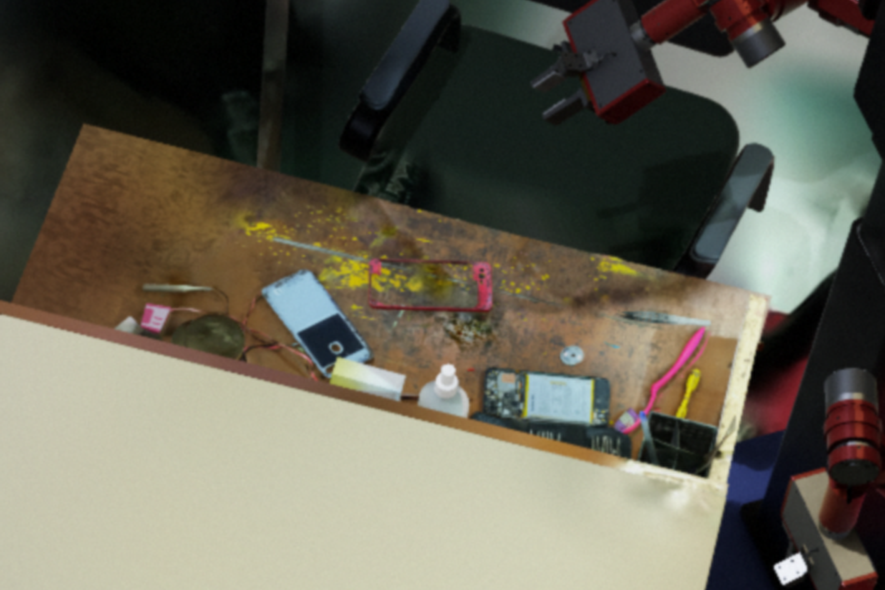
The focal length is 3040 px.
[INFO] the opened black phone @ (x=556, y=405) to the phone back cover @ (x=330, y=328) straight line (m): 0.30
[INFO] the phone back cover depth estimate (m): 3.78
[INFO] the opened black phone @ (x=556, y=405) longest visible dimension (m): 0.16
